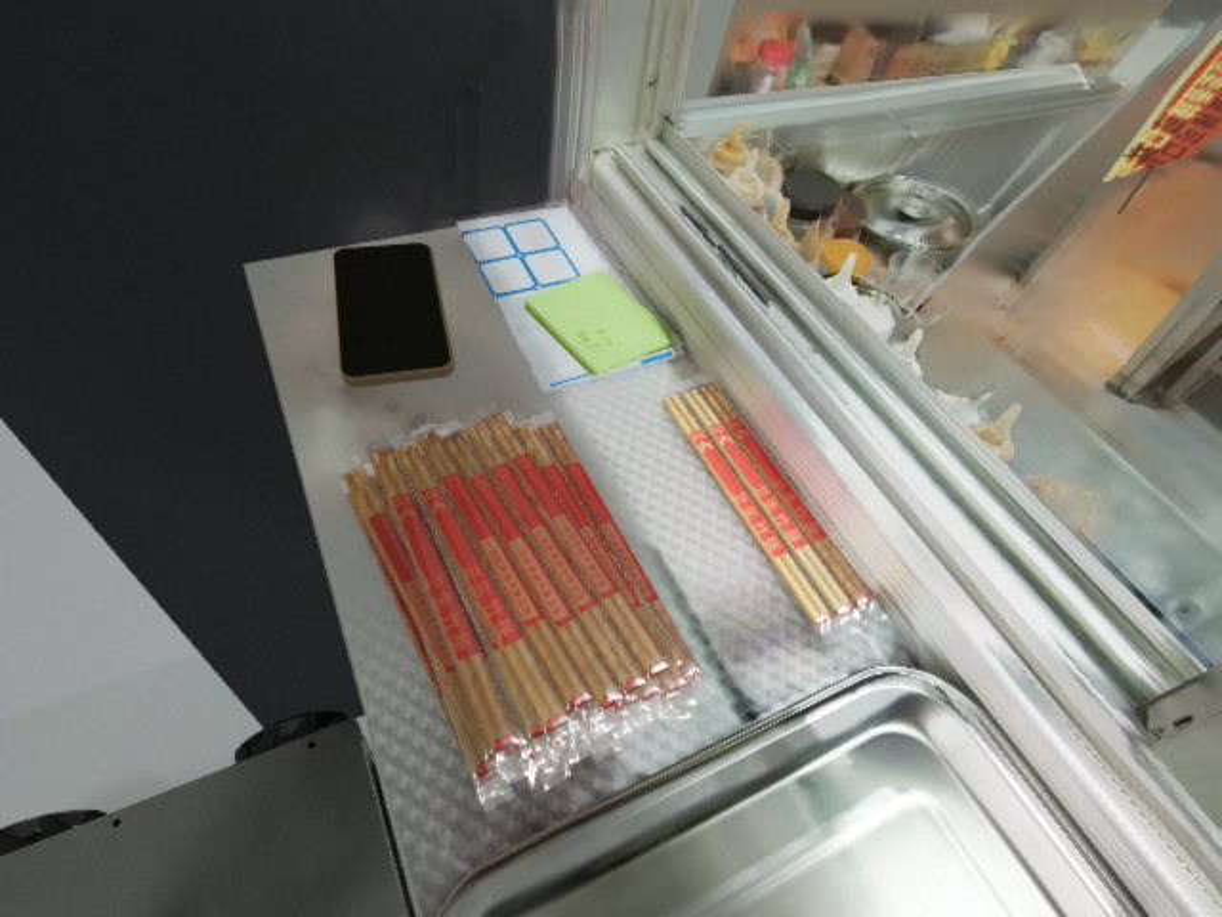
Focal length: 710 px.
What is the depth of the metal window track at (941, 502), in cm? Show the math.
Real size: about 10.7 cm
Endpoints: (857, 575), (996, 455)
Size in pixels = sqrt((996 - 857)^2 + (575 - 455)^2) = 184 px
Depth = focal length * real size / size in pixels = 710 * 10.7 / 184 = 41.3 cm
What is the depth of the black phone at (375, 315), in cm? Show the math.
Real size: about 7.7 cm
Endpoints: (338, 318), (444, 310)
Size in pixels = sqrt((444 - 338)^2 + (318 - 310)^2) = 106 px
Depth = focal length * real size / size in pixels = 710 * 7.7 / 106 = 51.6 cm
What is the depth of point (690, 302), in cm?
53.2
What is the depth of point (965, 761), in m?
0.366
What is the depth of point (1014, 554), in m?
0.391
